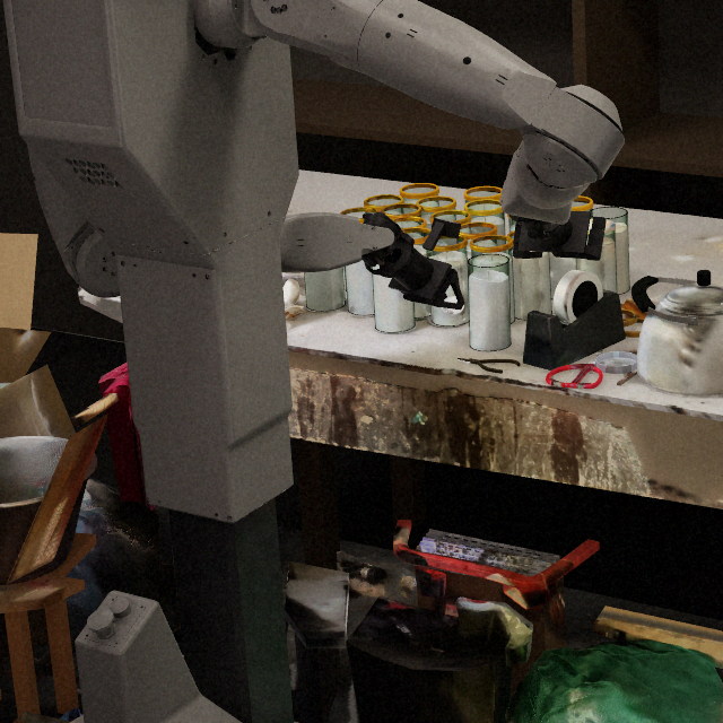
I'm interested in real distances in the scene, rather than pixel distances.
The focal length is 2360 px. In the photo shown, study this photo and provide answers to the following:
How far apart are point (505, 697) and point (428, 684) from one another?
173mm

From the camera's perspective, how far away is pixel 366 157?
18.597ft

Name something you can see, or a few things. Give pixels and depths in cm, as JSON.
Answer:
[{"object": "metal kettle", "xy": [667, 356], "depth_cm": 367.6}, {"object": "wooden stool", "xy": [53, 592], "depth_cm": 407.3}, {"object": "black desktop tape dispenser", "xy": [546, 332], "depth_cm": 381.3}]

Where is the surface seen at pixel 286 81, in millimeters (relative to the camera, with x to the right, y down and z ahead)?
(-106, -394, 3331)

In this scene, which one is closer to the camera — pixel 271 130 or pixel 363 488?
pixel 271 130

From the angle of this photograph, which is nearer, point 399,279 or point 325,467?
point 399,279

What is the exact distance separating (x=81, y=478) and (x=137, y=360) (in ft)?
2.153

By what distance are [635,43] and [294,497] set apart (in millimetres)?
1248

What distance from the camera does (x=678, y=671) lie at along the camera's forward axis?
4111 millimetres

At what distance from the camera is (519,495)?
520.5 centimetres

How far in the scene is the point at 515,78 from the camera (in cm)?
293.1

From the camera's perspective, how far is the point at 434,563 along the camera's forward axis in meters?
4.181

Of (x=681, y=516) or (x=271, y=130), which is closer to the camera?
(x=271, y=130)

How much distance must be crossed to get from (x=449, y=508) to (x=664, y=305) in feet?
5.072

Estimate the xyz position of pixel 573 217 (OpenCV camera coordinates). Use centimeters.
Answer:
(31.4, -21.4, 350.5)

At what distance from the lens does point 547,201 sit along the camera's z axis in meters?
3.133

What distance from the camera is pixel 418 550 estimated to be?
4.260 meters

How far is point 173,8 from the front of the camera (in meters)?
3.095
